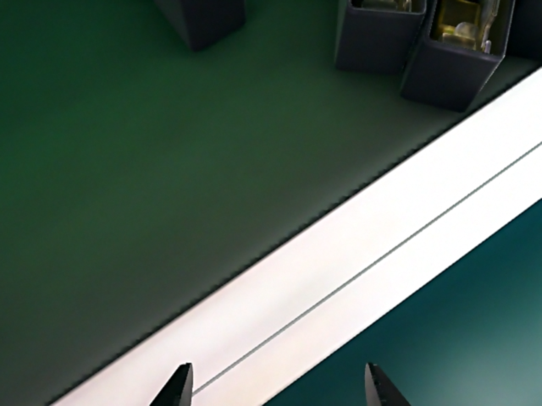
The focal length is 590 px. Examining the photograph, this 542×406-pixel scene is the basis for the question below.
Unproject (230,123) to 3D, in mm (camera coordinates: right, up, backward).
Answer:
(-15, 30, -223)

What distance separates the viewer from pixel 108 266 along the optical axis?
0.207 meters

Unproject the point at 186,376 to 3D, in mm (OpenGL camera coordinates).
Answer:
(-17, -35, -119)

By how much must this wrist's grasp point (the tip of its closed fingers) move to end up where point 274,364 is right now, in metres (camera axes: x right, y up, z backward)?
(-0.001, -0.013, -0.053)

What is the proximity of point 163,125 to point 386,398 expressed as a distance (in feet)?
0.473

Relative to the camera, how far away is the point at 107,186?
0.216 metres

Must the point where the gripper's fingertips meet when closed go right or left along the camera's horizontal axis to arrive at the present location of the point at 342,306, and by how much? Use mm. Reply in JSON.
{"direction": "right", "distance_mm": 21}

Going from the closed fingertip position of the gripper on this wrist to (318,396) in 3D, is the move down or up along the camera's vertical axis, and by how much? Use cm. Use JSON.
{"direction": "down", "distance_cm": 2.7}

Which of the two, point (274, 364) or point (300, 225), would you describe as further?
point (300, 225)

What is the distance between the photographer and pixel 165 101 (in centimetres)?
22.6

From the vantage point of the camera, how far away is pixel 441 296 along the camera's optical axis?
0.669 feet

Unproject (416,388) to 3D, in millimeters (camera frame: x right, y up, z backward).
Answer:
(48, -62, -195)

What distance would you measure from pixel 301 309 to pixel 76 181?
0.096 metres

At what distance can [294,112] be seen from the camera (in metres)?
0.225

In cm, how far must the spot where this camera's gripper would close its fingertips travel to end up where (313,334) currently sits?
5.7

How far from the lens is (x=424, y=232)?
194 millimetres

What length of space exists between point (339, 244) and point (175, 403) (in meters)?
0.095

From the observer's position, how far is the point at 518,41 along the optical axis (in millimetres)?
219

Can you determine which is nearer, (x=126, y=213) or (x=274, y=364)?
(x=274, y=364)

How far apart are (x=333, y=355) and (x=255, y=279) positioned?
0.126 feet

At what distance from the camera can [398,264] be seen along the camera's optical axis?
190mm

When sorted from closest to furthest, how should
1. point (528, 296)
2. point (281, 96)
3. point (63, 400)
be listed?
1. point (63, 400)
2. point (528, 296)
3. point (281, 96)

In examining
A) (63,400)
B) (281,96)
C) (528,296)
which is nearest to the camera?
(63,400)

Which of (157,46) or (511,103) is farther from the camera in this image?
(157,46)

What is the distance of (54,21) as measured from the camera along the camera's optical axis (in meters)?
0.237

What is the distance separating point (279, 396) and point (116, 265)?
0.237 ft

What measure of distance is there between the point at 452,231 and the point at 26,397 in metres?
0.151
